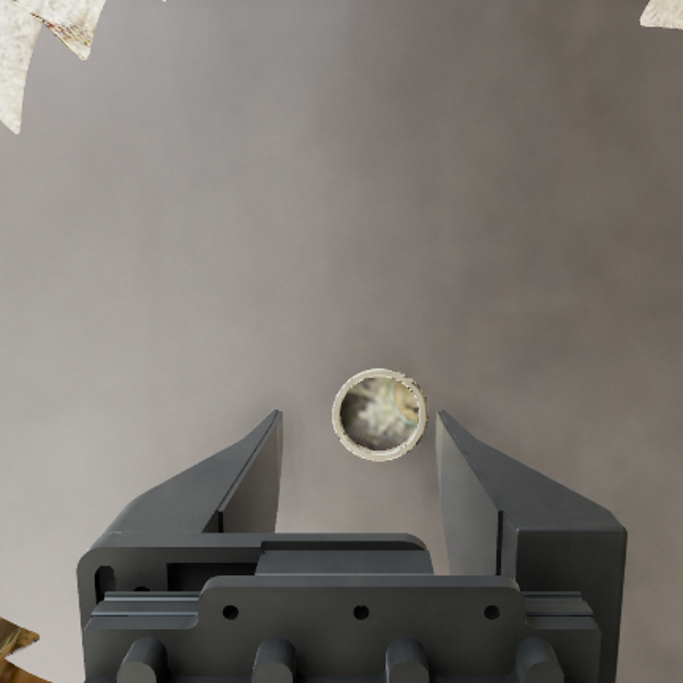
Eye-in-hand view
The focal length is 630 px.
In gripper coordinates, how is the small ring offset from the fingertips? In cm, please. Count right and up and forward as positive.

0.1, 1.4, 1.2

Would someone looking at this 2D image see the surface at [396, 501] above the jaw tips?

no

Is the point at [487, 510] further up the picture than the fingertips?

no

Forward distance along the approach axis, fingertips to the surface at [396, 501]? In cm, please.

1.2

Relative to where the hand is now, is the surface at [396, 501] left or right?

right

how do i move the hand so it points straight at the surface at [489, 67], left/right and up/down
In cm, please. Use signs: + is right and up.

3.9, 10.7

